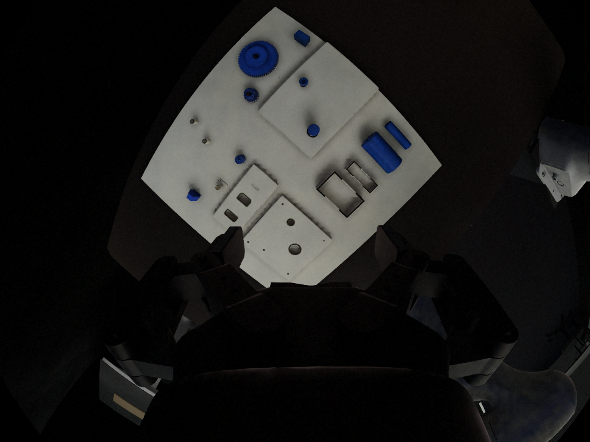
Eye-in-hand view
Q1. What's the sideways correction so the jaws line up with the surface at 464,147 in mm? Digits only. Count left as positive.
A1. -279

Q2. How close are the fingertips to the large blue gear at 266,66, distance-wise in mm? Digits only.
A2. 283

Q3. Is the large blue cylinder at 386,162 further left than the gripper is?
A3. no

Q4. Relative to my fingertips, how far to the side is the surface at 417,17 in mm? Digits only. Use signs: + is left.
A4. -188

Q5. How far to go forward till I'm level with the large blue cylinder at 386,162 in mm? Digits only.
A5. 189

Q6. Should the end effector go left or right so it's aligned with the surface at 409,35?
A6. right

Q7. How far up or down in the gripper frame must the TCP shift to be aligned with the large blue cylinder at 386,162 in mm? Digits only. Use signs: + is down.
A7. -30

Q8. Need depth of the surface at 417,17 from the camera. [mm] Digits only.
A8. 264

